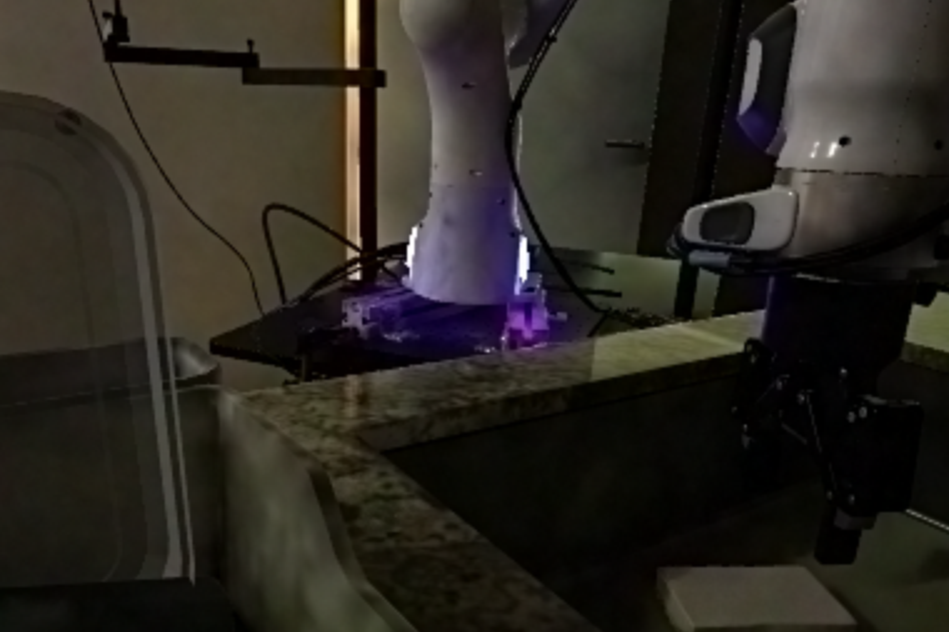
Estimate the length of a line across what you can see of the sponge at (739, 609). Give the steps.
Real span ~ 12.0 cm
Endpoints: (664, 609), (845, 609)
Span in the image = 845 - 664 = 181 px
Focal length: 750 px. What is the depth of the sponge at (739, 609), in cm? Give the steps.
Depth = focal length * real span / span in the image = 750 * 12.0 / 181 = 49.7 cm
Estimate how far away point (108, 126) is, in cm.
190.3
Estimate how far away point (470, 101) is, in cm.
85.7
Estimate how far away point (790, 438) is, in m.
0.687
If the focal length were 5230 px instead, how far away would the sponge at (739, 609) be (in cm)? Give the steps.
Depth = focal length * real span / span in the image = 5230 * 12.0 / 181 = 346.7 cm
